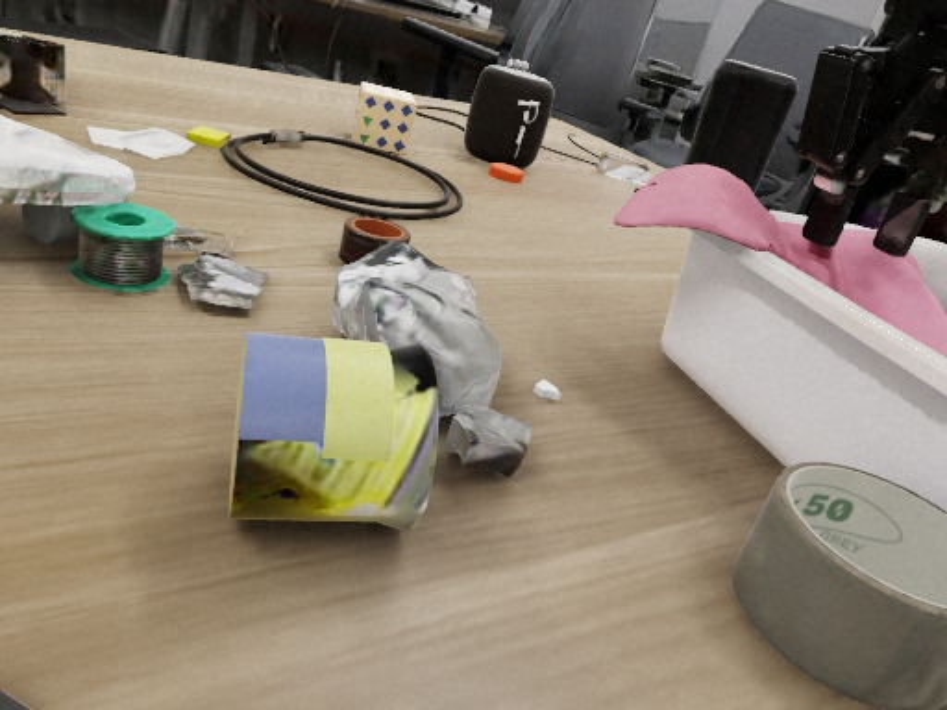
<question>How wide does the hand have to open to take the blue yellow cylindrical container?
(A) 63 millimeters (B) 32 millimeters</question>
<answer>(A)</answer>
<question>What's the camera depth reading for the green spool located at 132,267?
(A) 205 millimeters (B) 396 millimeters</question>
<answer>(B)</answer>
